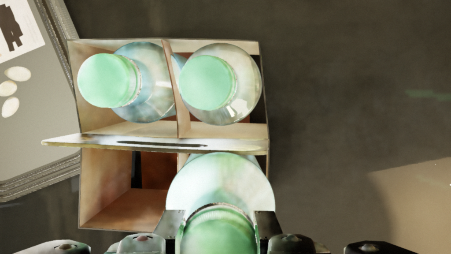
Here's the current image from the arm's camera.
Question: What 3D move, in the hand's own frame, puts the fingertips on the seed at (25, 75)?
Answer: left by 15.7 centimetres; up by 6.5 centimetres; forward by 22.7 centimetres

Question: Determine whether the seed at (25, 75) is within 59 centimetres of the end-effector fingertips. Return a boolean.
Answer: true

